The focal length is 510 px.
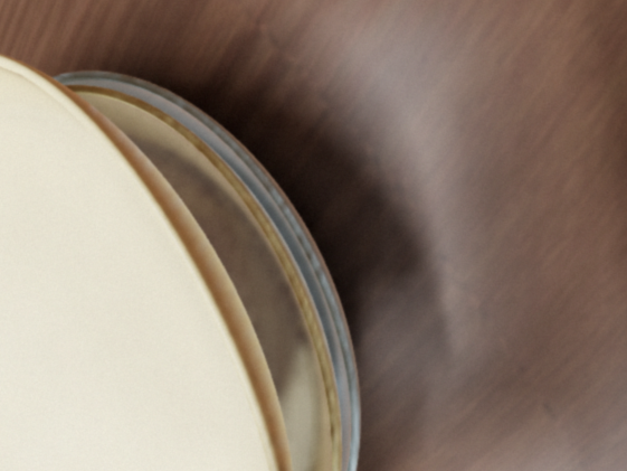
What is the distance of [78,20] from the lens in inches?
6.12

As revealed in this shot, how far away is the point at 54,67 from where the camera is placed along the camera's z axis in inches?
6.44

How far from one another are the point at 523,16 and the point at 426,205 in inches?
2.04

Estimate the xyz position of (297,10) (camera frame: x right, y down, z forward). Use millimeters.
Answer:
(-4, -59, 126)

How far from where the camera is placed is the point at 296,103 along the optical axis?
5.13 inches

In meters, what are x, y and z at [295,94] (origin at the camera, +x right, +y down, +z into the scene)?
(-0.005, -0.037, 0.130)

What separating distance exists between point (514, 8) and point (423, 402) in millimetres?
103

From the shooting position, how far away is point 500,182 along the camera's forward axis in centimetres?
11.4

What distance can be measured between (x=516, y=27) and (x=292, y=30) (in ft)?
0.186

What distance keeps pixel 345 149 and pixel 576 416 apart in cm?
9.1

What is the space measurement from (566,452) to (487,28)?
4.29 inches

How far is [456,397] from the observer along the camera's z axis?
12.6cm

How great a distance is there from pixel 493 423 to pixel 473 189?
0.061 meters

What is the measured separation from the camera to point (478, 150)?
0.114 m

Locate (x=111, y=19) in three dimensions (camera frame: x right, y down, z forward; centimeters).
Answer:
(-6.6, -7.3, 15.0)

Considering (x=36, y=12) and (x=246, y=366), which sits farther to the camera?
(x=36, y=12)

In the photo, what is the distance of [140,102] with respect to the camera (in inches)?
4.53

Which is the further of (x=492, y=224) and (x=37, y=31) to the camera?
(x=37, y=31)

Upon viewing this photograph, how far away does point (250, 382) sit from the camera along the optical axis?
2.76 inches

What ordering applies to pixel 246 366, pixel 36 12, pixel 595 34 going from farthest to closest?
pixel 36 12 > pixel 595 34 > pixel 246 366

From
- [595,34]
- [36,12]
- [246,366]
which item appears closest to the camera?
[246,366]

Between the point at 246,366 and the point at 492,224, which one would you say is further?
the point at 492,224

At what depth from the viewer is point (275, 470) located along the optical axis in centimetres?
7.1
